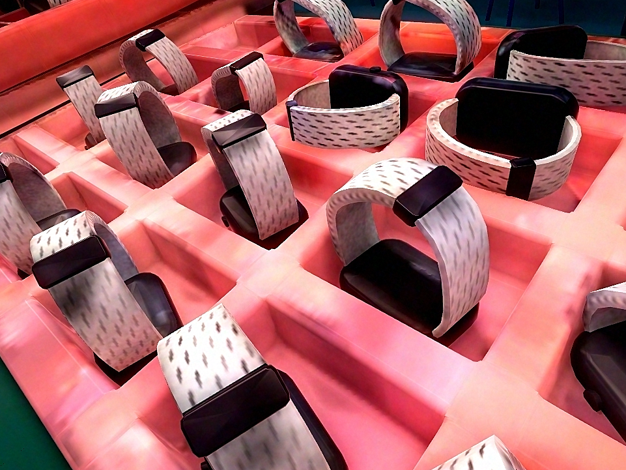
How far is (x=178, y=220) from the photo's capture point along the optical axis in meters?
0.208

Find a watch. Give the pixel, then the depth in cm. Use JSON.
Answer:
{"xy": [469, 43], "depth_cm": 25.8}

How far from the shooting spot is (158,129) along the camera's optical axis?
0.295 metres

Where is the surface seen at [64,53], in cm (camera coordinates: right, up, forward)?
(-19.4, 14.2, 34.3)

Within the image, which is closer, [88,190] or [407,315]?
[407,315]

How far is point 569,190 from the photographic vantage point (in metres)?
0.201

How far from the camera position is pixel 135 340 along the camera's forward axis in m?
0.157

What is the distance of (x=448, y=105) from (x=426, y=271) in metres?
0.084

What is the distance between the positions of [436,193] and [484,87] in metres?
0.098

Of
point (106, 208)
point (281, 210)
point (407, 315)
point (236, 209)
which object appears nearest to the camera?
point (407, 315)

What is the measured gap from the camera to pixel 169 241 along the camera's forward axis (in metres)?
0.203

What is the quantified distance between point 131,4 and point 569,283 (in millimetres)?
387

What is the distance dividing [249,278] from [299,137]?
0.093m

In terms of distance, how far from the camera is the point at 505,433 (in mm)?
112

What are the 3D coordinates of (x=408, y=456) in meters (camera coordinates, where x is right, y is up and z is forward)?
(0.029, -0.068, 0.136)

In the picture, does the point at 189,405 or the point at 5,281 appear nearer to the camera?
the point at 189,405

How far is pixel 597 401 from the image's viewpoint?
0.127 metres

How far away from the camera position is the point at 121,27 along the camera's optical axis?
366mm
